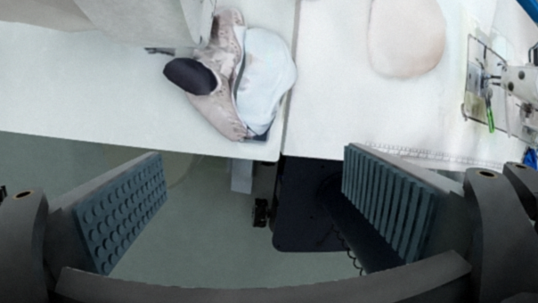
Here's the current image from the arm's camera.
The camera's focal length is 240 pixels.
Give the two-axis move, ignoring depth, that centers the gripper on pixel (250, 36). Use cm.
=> left: 0.2 / up: 11.7
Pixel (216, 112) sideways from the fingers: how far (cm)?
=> left: 4.8
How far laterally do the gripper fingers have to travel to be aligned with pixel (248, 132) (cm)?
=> left: 0.5
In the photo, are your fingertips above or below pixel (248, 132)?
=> below
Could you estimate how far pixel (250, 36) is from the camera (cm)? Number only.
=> 28.3
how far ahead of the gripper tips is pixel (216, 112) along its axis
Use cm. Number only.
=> 20.2
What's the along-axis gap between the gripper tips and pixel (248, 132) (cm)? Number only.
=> 21.7
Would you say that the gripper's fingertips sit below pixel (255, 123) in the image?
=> yes
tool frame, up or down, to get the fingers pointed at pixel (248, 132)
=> down
